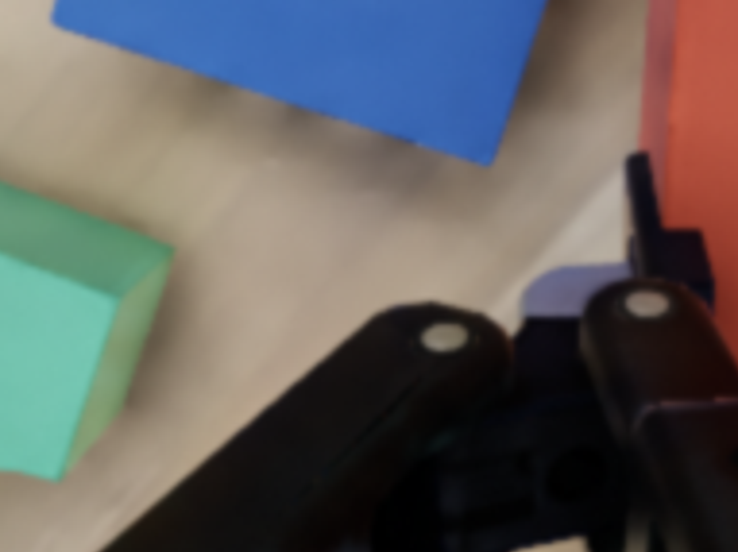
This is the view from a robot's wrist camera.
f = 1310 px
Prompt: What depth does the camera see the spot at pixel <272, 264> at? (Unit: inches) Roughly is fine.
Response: Somewhere near 10 in.

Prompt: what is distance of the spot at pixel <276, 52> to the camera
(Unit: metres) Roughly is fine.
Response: About 0.21 m.

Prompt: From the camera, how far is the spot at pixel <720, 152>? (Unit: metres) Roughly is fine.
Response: It's 0.13 m away.

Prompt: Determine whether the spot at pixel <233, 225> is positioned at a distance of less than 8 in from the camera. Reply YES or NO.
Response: NO

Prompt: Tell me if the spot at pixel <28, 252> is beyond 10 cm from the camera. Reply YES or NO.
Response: YES

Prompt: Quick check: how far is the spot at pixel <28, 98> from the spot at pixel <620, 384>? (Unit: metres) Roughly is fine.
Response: Somewhere around 0.18 m.

